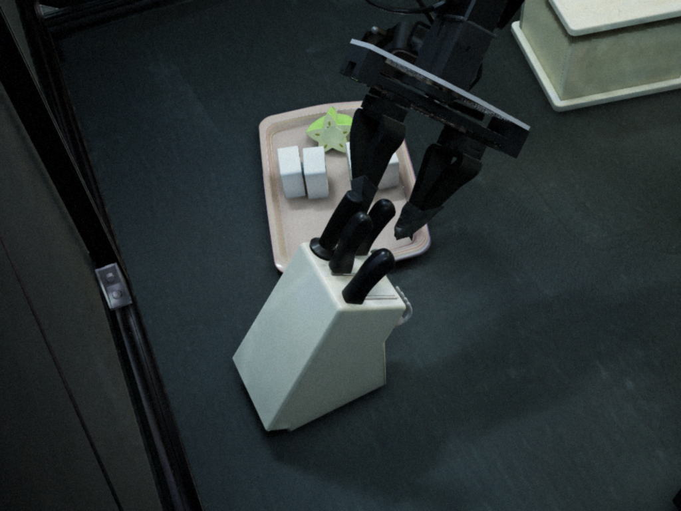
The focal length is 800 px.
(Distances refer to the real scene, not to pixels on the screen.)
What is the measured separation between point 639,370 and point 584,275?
0.338 feet

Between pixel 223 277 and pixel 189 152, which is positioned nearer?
pixel 223 277

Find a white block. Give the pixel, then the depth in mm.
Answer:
(311, 179), 785 mm

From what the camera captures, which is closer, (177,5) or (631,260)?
(631,260)

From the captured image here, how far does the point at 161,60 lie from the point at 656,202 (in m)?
0.581

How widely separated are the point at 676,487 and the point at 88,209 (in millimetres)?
510

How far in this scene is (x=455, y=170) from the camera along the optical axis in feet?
1.941

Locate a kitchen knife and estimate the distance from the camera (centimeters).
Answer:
(364, 221), 56.5 centimeters

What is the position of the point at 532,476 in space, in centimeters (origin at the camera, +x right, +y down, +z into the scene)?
(14.9, 17.1, 62.3)

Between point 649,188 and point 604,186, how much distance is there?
4.3 centimetres

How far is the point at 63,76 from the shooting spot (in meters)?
0.936

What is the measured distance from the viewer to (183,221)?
80.7 centimetres

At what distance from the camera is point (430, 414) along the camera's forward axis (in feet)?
2.169

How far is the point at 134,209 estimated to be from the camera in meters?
0.821

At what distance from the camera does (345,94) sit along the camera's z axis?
0.904 metres

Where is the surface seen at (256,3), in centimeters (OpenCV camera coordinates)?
(-10.7, -31.9, 101.9)

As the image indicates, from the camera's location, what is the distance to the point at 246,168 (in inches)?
33.27

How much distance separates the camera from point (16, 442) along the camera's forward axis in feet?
0.925
